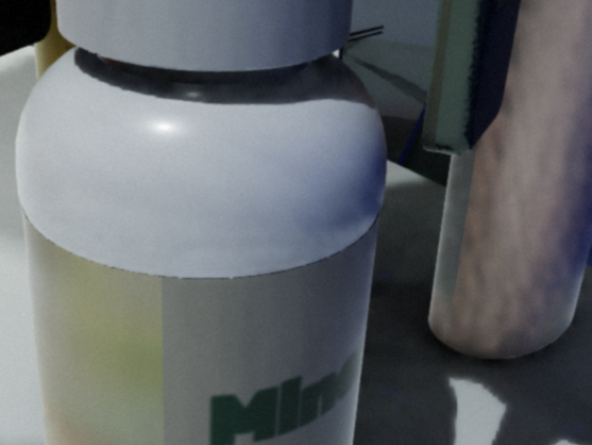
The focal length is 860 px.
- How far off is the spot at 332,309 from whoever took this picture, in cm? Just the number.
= 12.4
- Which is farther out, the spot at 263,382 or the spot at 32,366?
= spot at 32,366
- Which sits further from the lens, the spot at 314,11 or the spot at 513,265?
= spot at 513,265
